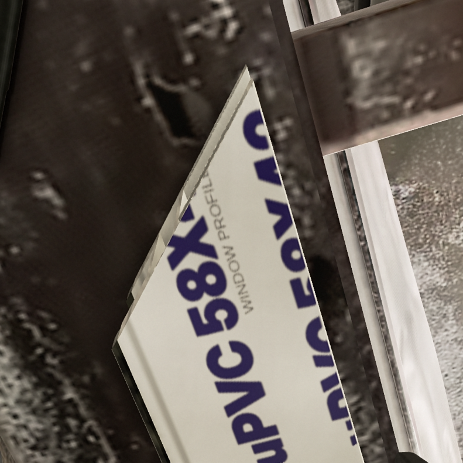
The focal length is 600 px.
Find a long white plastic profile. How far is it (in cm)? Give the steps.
Pixel: (199, 297)
Opposite edges: (124, 318), (307, 265)
Apparent size = √((307 − 124)² + (318 − 265)²) = 191 px
Actual size ≈ 5.1 cm
Depth = focal length × actual size / apparent size = 600 × 5.1 / 191 = 16.0 cm
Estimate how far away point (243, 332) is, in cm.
16.5
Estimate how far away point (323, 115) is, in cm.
20.2
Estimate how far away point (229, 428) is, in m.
0.176
